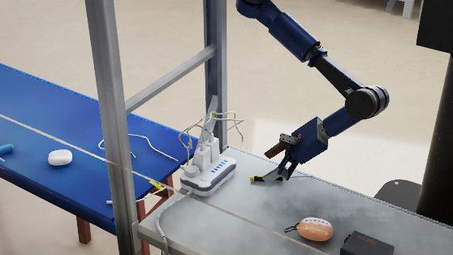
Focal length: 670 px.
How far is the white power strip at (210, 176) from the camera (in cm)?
177.5
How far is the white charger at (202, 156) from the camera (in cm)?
174.2
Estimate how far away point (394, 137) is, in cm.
310.4
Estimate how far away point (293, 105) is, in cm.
335.4
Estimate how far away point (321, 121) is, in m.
1.592
